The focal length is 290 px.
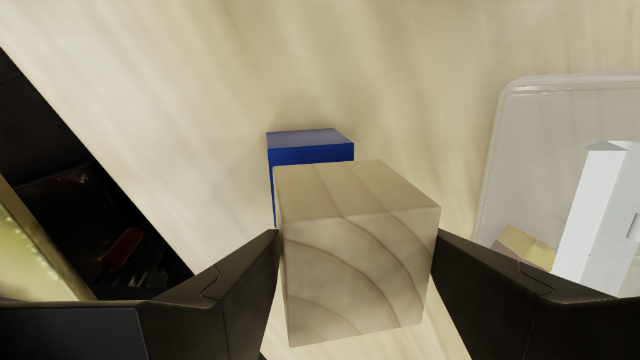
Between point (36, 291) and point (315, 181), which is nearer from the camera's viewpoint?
point (315, 181)

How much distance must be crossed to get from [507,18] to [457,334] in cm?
31.7

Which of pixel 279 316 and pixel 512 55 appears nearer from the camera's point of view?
pixel 512 55

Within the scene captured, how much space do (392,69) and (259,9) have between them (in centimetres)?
10.0

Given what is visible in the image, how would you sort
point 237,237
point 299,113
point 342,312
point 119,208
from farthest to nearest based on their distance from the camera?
point 119,208 > point 237,237 > point 299,113 > point 342,312

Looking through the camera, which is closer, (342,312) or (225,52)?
(342,312)

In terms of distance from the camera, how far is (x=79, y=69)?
0.586ft

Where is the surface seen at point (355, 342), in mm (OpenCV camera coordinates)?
(37, 170, 305)

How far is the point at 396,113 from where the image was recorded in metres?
0.23

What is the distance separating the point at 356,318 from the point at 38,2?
23.5 cm

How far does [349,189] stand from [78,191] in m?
0.98

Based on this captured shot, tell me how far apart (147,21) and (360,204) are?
0.580 feet

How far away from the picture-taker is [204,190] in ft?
0.72

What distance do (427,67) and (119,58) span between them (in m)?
0.21

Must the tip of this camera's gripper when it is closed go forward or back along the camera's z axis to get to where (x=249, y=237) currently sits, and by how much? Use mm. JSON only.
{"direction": "forward", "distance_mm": 128}

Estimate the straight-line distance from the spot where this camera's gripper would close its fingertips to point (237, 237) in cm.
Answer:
15.0

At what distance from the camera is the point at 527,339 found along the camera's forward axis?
0.205 feet

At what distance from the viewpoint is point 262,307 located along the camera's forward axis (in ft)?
0.28

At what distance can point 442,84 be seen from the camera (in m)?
0.23

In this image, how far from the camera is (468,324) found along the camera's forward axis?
0.08 meters

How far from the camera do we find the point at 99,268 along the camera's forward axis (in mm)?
896

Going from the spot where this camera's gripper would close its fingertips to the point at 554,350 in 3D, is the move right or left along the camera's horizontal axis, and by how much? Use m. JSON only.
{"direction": "right", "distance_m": 0.035}

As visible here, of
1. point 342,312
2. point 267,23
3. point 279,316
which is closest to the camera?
point 342,312

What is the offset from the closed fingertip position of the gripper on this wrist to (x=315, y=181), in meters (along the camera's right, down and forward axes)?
(-0.012, -0.023, 0.001)

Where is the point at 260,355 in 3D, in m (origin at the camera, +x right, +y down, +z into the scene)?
(-0.283, 0.839, 1.401)

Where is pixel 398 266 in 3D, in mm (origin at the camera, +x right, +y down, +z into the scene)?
(27, 29, 99)

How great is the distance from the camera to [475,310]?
7.9 centimetres
